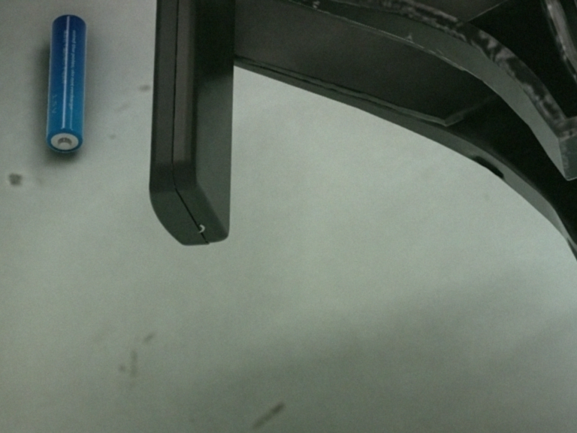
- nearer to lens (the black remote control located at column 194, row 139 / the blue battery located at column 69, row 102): black remote control
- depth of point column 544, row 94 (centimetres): 57
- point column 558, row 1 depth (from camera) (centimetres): 58
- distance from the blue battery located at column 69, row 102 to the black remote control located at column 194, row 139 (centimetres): 15
